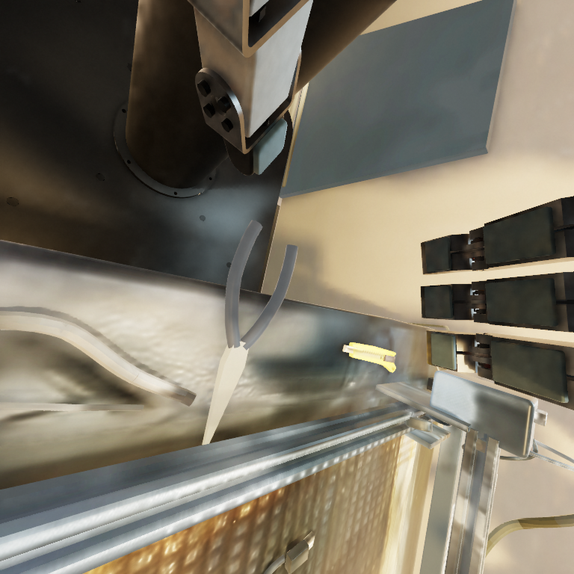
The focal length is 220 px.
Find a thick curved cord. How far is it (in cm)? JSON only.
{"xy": [495, 534], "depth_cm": 23.4}
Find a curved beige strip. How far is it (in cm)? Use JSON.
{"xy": [7, 321], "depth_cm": 9.0}
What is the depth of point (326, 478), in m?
0.237
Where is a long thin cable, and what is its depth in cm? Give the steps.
Position in the image: (302, 555)
Edges: (284, 567), (313, 541)
Size in the image = √((313 − 284)² + (567 − 541)²) = 39 px
Physical size ≈ 3.5 cm
Distance from the camera = focal length × physical size / size in the image = 220 × 3.5 / 39 = 19.7 cm
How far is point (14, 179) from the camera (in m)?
0.347
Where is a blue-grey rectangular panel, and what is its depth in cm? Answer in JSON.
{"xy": [426, 87], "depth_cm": 61.9}
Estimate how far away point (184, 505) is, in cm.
9.2
